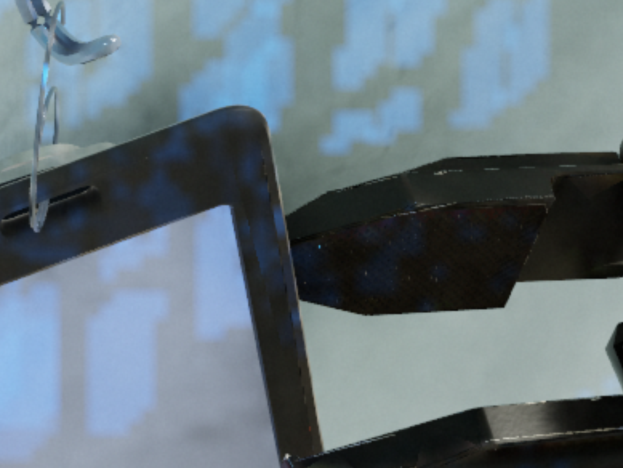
Question: The spot at (316, 262) vs the spot at (45, 24), which is nearer the lens?
Answer: The spot at (45, 24).

Question: What is the true 3D distance from the spot at (207, 18) to the spot at (71, 141)?
Answer: 2.7 cm.

Question: Depth estimate for the badge holder @ (124, 287), please.
Answer: 52.0 cm.

Question: For this image, is the spot at (69, 108) less than 77 cm away from the camera?
Answer: Yes.

Question: Looking at this photo, what's the depth of the spot at (397, 71)?
Answer: 57.2 cm.

Question: What's the distance from my viewpoint to the spot at (71, 141)?
Answer: 51.7 cm.

Question: Tell me if the spot at (207, 18) is nearer to the camera than 30 cm.
Answer: No.

